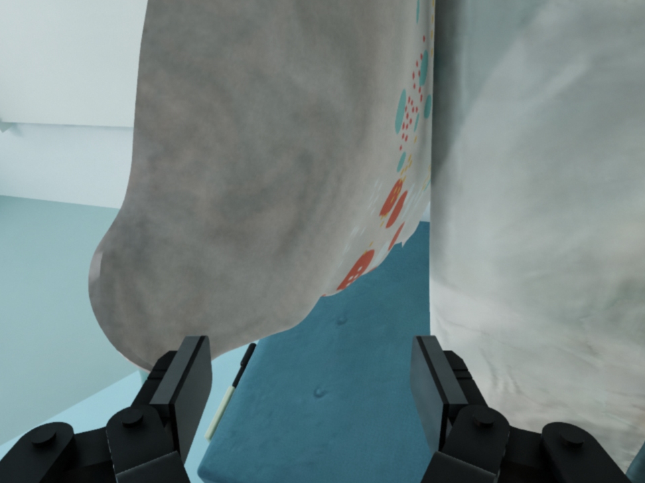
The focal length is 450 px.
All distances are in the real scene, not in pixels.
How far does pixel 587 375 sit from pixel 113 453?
473 mm

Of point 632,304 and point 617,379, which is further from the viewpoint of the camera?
point 617,379

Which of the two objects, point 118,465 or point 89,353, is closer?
point 118,465

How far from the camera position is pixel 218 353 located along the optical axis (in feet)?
0.694

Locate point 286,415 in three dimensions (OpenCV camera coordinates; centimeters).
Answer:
(-8.7, 42.0, 109.0)

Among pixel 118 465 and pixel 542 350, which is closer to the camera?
pixel 118 465

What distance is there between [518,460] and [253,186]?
13.3cm

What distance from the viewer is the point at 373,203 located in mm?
288

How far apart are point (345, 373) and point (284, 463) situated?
0.255 metres

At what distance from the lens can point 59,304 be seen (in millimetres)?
1682

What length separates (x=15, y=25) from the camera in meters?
1.484

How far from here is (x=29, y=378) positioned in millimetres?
1455

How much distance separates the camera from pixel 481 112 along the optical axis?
1.012 feet

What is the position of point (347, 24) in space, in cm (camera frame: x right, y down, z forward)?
(1.0, -8.5, 17.5)

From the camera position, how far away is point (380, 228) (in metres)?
0.356

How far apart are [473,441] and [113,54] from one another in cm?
164.9

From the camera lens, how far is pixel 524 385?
500mm
